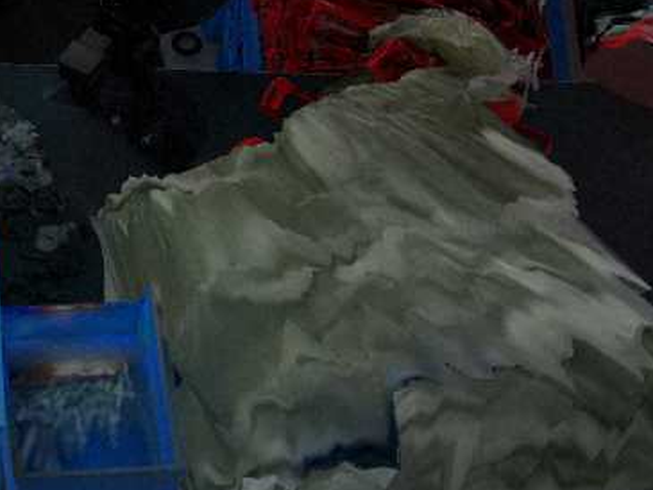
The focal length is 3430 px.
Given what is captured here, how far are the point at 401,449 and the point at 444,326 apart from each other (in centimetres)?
15.7

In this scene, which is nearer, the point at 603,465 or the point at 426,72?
the point at 603,465

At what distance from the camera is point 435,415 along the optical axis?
403.8cm

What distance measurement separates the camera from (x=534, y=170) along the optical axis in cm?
437.1

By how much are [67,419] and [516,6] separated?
102.5 centimetres

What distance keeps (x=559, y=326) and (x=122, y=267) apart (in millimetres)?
569

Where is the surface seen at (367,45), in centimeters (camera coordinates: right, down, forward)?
(5.7, -27.5, 473.1)

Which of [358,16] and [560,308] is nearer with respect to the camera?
[560,308]

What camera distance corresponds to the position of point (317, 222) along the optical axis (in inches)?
167.49

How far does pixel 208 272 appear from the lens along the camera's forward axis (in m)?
4.191

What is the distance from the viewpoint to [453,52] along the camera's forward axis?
4538 mm

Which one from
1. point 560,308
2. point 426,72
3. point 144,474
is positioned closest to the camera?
point 144,474

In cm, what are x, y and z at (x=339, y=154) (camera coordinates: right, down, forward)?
(1.6, -11.4, 431.7)

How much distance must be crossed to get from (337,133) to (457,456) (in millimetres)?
468

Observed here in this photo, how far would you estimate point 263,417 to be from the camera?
3.970 meters

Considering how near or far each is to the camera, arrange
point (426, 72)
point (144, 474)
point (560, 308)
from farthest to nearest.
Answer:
point (426, 72) → point (560, 308) → point (144, 474)

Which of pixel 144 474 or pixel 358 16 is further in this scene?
pixel 358 16

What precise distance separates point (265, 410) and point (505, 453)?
329mm

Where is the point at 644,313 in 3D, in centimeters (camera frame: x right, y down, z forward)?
(38.8, 8.4, 418.2)

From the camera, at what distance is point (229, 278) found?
163.46 inches

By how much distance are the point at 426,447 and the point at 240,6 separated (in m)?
1.124

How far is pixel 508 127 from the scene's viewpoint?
4.387 m

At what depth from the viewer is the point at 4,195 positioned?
14.631ft
